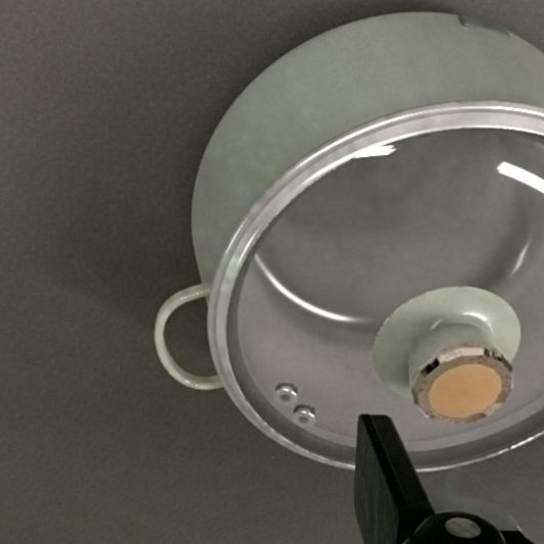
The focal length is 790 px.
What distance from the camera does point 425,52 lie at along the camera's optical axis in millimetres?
404

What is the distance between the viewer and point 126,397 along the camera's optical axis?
0.622 meters

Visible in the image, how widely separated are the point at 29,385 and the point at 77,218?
0.159m

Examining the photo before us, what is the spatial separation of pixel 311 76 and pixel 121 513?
0.456m

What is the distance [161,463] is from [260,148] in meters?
0.358

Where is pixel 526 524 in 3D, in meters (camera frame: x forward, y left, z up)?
(0.755, -0.240, -0.239)

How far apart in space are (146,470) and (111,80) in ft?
1.138

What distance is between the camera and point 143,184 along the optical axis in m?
0.518

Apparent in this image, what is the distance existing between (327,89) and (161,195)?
0.539ft

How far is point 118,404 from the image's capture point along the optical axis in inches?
24.61

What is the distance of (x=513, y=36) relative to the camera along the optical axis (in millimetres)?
447

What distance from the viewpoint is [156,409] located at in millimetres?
632

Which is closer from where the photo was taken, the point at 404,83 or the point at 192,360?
the point at 404,83

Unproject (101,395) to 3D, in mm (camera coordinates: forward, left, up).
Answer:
(618, 136, -99)

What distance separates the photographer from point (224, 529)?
0.723 meters

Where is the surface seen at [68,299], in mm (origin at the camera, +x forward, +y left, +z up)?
(564, 148, -20)

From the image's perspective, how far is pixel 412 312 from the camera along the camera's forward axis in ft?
1.274

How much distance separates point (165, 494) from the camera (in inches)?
27.16

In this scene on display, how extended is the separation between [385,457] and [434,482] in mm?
609
